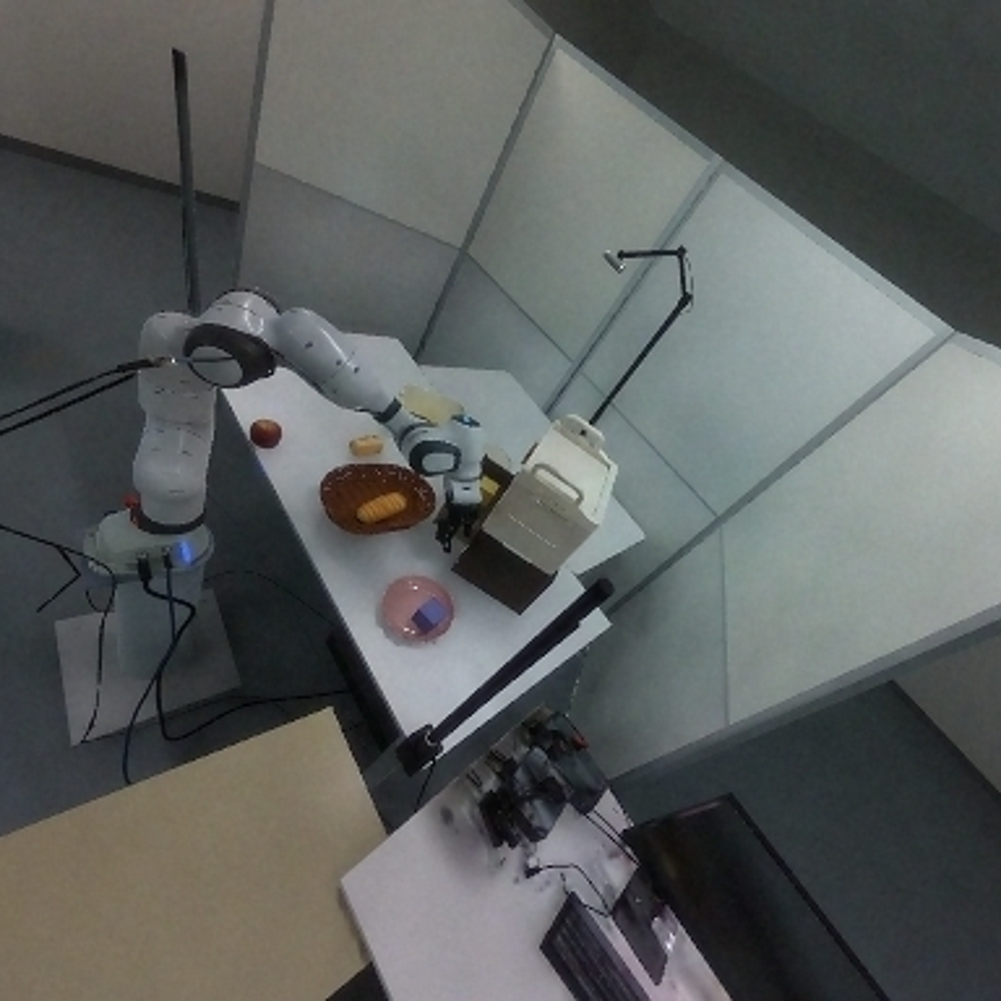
Measure the cream box at pixel (574, 509) for me, longest side. Give it in cm. Round it. Write numbers in words.
Forty-five centimetres.

Width across the cream box at pixel (574, 509), please. Give it in cm. Round it. Write numbers in words.
Twenty-five centimetres.

In this picture, how far from the camera is the cream box at pixel (574, 509) in cm? Round it. Write numbers in words.
One hundred eleven centimetres.

